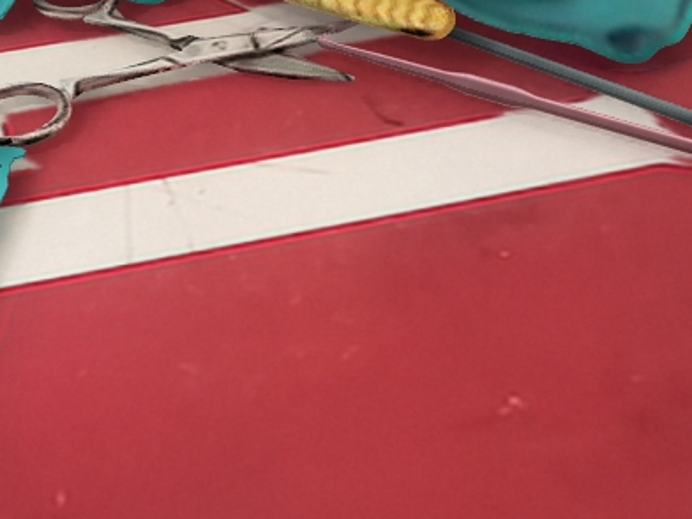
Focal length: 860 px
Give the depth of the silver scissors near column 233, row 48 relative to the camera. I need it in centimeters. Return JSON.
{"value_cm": 20.1}
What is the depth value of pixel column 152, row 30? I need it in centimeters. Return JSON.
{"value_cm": 21.0}
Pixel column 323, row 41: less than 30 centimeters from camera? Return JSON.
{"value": true}
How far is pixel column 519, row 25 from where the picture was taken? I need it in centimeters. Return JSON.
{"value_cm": 19.5}
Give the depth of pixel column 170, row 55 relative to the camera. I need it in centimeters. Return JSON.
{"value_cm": 20.0}
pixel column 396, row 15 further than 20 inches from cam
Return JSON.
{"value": false}
